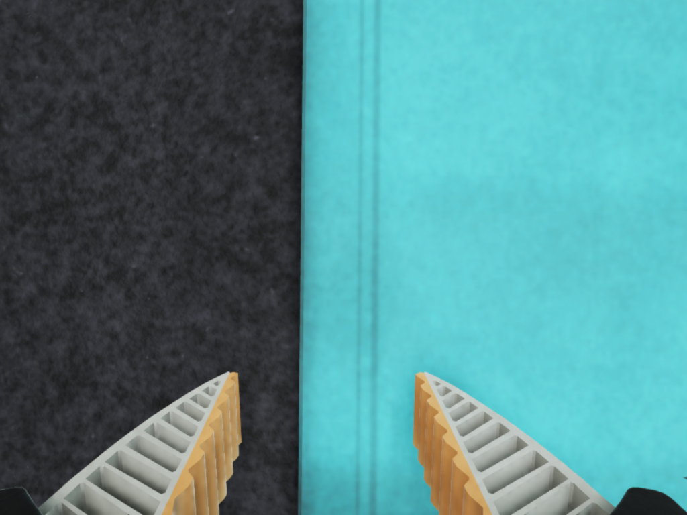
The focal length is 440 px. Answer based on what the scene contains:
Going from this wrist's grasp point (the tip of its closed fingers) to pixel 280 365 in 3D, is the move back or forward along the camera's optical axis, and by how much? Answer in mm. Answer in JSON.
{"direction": "forward", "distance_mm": 29}

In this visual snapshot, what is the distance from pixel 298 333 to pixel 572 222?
0.238ft

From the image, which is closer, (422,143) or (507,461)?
(507,461)

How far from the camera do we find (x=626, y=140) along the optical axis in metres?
0.103

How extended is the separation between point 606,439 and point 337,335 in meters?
0.068

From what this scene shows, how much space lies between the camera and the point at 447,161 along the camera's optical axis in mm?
106

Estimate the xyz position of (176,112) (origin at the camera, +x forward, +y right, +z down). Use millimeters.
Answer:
(116, -44, -38)

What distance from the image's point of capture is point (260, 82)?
4.49 inches

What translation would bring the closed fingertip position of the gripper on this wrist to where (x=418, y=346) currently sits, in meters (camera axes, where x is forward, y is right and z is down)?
(0.022, 0.021, -0.007)

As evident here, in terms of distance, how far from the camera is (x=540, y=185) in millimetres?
104

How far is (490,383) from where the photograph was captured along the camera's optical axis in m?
0.105

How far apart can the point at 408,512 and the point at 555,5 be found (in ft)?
0.418

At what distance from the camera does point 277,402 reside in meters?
0.113

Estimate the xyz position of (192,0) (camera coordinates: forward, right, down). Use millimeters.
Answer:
(116, -40, -68)

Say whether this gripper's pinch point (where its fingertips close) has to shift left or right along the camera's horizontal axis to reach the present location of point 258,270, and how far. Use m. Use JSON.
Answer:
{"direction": "left", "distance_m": 0.019}

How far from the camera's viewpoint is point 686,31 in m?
0.102

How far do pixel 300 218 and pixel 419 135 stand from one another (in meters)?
0.036

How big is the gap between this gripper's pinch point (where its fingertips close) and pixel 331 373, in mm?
24

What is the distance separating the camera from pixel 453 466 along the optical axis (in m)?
0.060

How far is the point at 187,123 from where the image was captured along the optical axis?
0.116 meters

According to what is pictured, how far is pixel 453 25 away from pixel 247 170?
0.205ft

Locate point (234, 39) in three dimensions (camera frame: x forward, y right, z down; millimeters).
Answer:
(115, -29, -57)

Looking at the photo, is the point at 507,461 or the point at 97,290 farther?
the point at 97,290

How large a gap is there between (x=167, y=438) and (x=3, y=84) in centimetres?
11.3
